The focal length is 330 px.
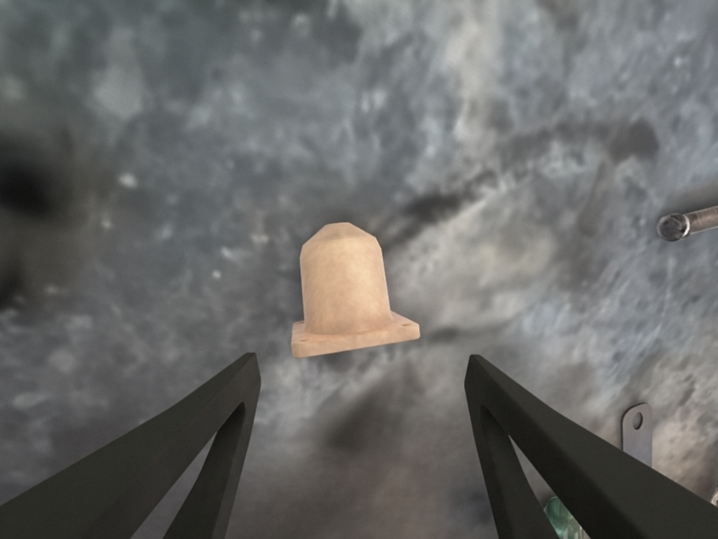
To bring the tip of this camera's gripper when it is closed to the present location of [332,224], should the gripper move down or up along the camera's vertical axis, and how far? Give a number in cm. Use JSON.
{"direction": "up", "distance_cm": 4.8}

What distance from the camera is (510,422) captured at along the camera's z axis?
0.255 feet

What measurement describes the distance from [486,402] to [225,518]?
0.247 ft

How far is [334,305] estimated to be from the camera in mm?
109

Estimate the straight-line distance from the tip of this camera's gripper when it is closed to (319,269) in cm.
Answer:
3.5

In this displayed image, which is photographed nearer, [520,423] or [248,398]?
[520,423]

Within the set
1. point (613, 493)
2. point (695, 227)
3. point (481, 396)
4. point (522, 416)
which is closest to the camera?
point (613, 493)

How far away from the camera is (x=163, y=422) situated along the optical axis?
67 millimetres

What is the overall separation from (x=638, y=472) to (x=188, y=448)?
0.081 metres

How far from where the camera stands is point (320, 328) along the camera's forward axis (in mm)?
111

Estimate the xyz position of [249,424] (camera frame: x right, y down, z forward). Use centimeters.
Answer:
(-3.3, 4.7, 10.1)

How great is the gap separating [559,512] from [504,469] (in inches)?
5.95

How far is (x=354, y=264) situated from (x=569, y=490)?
7.6 centimetres

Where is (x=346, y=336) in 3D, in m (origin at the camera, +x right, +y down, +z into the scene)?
(-0.004, 0.021, 0.104)

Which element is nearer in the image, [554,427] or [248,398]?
[554,427]

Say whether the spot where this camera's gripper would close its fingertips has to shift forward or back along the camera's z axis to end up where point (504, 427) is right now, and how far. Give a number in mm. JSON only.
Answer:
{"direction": "back", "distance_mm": 28}

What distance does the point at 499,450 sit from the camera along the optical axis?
3.53 inches

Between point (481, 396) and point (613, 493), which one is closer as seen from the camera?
point (613, 493)

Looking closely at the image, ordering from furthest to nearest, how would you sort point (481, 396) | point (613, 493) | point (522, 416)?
point (481, 396)
point (522, 416)
point (613, 493)

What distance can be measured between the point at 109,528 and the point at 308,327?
7.2 centimetres

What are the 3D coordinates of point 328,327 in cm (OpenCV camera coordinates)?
(-1.0, 1.9, 11.0)

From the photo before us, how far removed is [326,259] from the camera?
110 millimetres

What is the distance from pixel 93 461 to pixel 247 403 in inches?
1.75

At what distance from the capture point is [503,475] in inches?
3.39

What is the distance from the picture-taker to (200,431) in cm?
7.2

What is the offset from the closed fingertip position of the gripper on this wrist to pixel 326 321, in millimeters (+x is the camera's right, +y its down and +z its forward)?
(-12, -15, 2)

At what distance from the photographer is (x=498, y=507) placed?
85 mm
